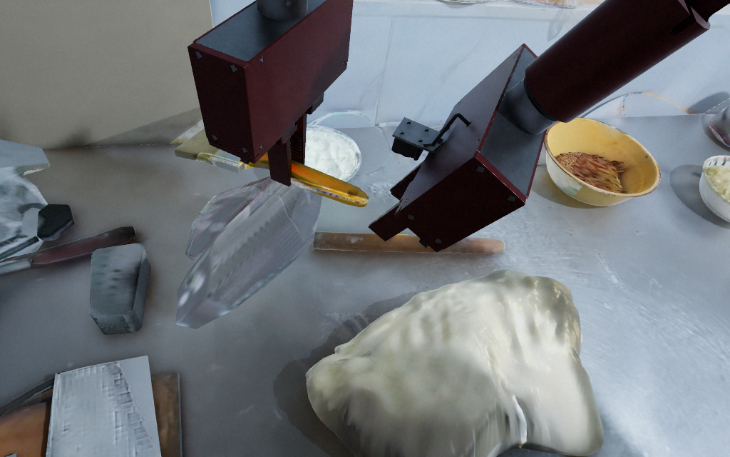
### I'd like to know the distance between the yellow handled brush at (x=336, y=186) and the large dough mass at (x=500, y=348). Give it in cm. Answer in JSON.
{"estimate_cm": 26.2}

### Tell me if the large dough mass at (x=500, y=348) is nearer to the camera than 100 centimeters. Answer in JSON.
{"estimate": true}

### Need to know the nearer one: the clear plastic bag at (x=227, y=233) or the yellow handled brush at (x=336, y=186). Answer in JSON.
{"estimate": "yellow handled brush"}

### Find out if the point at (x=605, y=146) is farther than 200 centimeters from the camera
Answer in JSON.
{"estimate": false}

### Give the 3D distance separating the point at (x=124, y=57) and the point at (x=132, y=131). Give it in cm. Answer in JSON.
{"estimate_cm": 13.6}

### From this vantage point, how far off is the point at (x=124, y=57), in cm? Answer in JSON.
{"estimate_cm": 64.8}

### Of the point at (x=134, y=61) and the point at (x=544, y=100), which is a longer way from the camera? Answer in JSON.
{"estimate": "point at (x=134, y=61)"}

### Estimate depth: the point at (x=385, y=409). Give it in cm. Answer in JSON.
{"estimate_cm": 45.4}

